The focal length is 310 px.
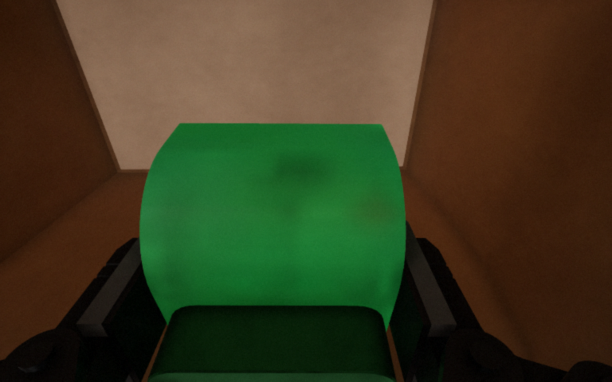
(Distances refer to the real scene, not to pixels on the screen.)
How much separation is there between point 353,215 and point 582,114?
11.3 centimetres

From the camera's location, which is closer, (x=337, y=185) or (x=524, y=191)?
(x=337, y=185)

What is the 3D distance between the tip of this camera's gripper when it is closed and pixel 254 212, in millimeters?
28

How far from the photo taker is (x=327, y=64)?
240 millimetres

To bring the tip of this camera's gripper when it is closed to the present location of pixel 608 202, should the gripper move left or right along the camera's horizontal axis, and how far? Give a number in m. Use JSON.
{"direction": "right", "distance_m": 0.112}

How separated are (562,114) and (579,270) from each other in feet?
0.211

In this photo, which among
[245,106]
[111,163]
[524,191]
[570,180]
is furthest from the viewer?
[111,163]

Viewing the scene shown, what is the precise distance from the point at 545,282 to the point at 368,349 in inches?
4.39

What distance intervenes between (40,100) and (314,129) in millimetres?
222

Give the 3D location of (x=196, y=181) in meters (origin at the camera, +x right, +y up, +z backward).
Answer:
(-0.026, 0.002, -0.073)

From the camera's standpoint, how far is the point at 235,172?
0.244ft

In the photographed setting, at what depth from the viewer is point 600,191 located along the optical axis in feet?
0.357

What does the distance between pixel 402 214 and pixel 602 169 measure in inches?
3.59

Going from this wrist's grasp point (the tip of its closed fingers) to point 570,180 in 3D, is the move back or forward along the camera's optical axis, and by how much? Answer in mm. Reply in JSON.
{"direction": "forward", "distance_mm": 27}

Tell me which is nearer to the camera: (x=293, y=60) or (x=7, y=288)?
(x=7, y=288)

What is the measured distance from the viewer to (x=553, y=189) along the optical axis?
0.437 ft

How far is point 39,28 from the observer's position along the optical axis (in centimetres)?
20.8

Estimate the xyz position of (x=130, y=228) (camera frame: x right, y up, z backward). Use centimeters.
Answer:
(-12.4, -2.6, -21.6)

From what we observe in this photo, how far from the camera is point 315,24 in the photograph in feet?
0.739

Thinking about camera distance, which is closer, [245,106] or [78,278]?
[78,278]

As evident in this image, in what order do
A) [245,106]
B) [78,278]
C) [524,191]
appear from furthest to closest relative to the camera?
[245,106]
[78,278]
[524,191]

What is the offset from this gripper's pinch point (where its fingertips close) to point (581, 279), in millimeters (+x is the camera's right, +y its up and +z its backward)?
(112, -16, -20)

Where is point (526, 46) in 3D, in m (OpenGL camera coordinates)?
(0.105, 0.069, -0.146)

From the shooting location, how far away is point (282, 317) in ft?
0.254

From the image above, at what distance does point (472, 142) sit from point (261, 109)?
0.532 feet

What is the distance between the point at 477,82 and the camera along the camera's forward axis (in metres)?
0.183

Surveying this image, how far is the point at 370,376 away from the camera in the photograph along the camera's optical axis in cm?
6.8
